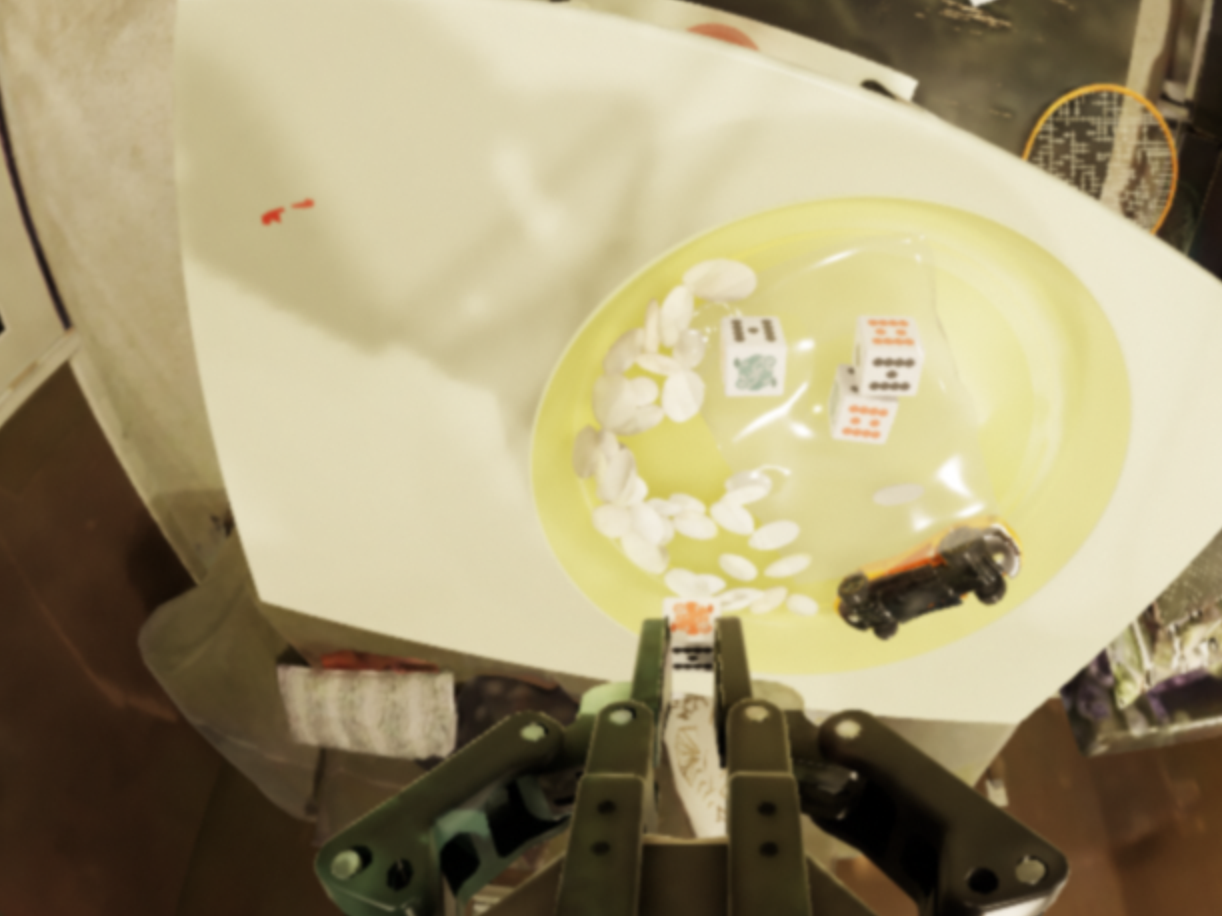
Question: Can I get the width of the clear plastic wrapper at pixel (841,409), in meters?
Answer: It measures about 0.070 m.

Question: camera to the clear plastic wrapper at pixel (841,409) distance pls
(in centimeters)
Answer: 17.2 cm or so.

